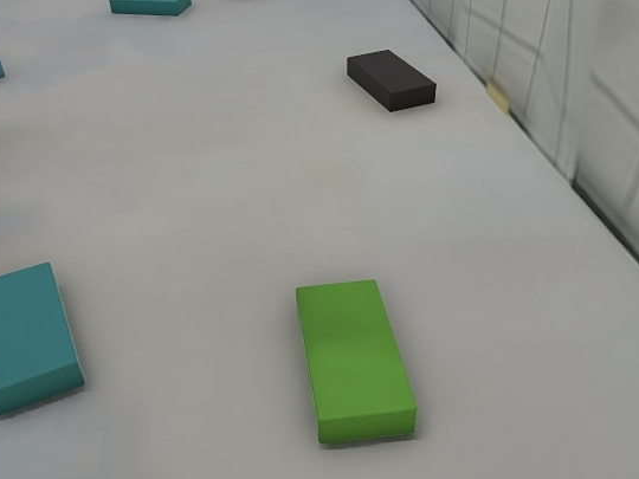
| camera depth of the green block seen at (x=335, y=331) | 9 in |
| measured depth of the teal block seen at (x=5, y=314) | 9 in |
| measured depth of the black block seen at (x=388, y=89) | 15 in |
